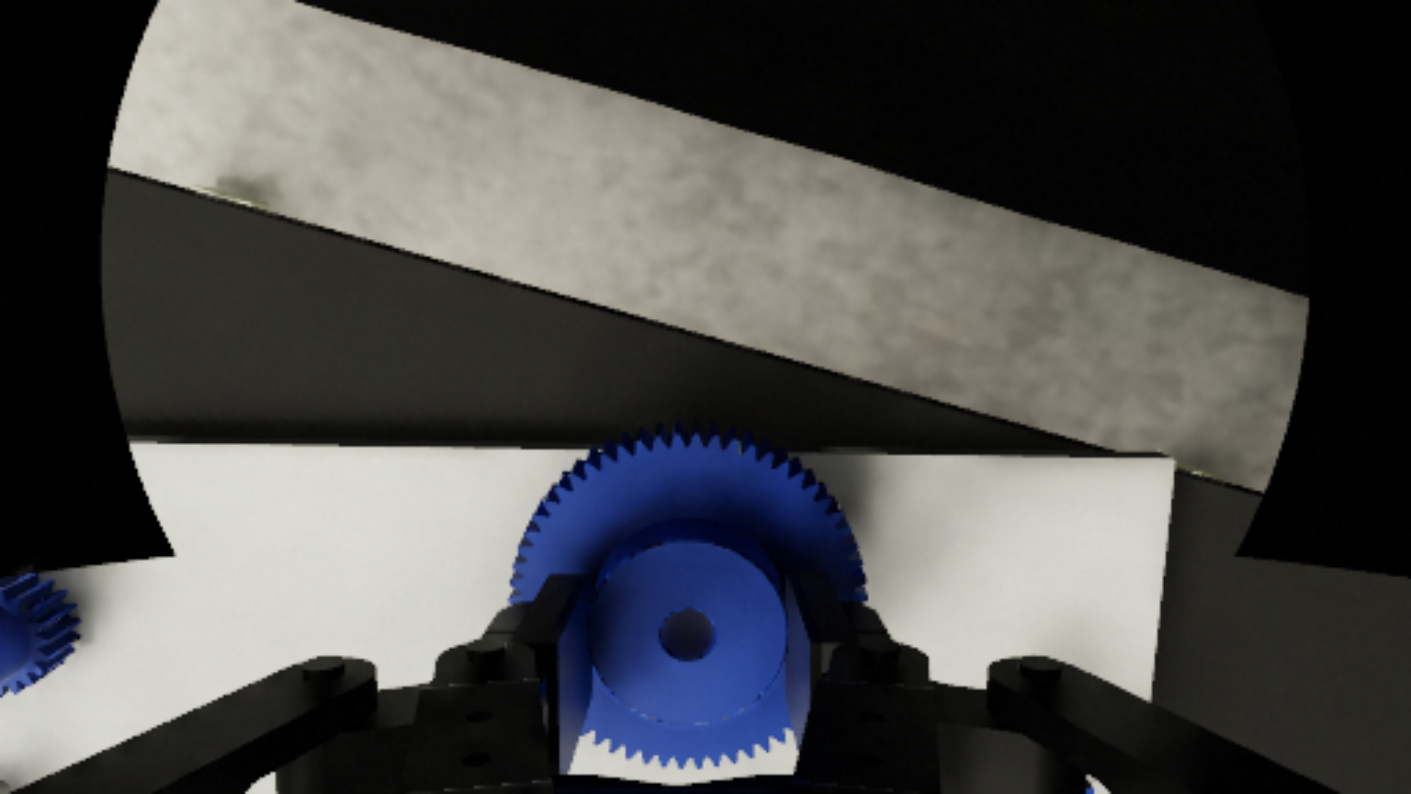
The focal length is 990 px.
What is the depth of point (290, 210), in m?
1.121
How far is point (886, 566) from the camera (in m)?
0.199
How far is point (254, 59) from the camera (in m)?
1.091
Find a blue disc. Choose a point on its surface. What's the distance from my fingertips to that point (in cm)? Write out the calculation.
Where the fingertips would meet: pixel (688, 643), depth ≈ 16.3 cm
Blue disc: pixel (640, 525), depth ≈ 16.9 cm
Ahead = object depth − fingertip depth = 16.9 − 16.3 = 0.6 cm
Right of the fingertips ≈ -0.8 cm
Down from the fingertips ≈ -1.9 cm
Total distance = √(ahead² + right² + down²) = √(0.6² + (-0.8)² + (-1.9)²) = 2.1 cm
